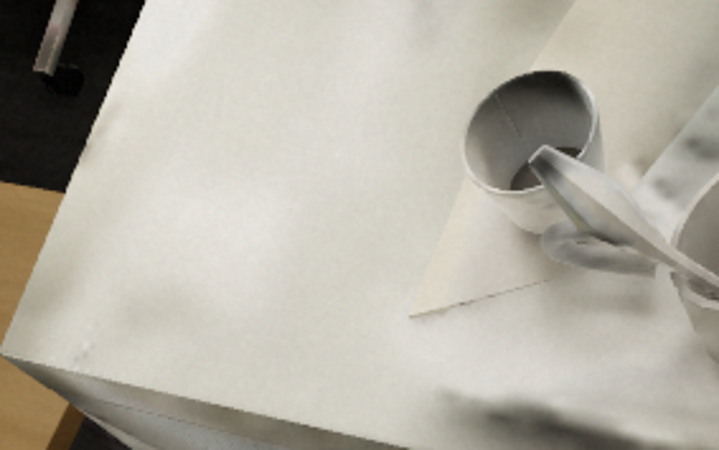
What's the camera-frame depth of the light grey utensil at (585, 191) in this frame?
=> 436 mm
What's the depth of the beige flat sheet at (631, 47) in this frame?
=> 582 mm
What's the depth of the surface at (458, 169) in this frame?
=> 596 mm
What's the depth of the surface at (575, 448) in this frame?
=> 500 mm
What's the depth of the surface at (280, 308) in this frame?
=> 604 mm
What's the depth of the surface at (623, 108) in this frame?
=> 567 mm
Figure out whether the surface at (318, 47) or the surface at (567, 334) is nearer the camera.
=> The surface at (567, 334)
